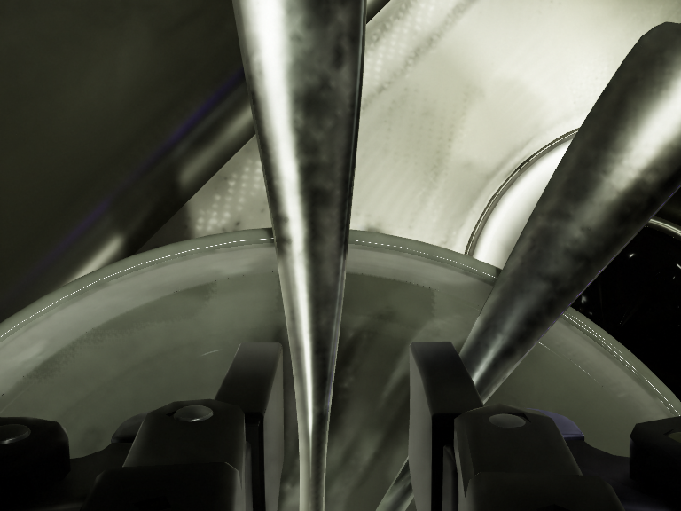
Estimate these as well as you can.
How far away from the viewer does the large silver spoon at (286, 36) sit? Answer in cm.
The large silver spoon at (286, 36) sits about 12.0 centimeters away.
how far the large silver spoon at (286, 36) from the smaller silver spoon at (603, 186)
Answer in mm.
Somewhere around 56 millimeters.
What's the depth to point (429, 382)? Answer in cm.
Maybe 11.0 centimeters.
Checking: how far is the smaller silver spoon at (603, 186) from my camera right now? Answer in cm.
The depth is 12.7 centimeters.
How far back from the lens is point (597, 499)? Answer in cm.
Approximately 6.1 centimeters.
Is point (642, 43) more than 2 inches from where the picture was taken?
Yes
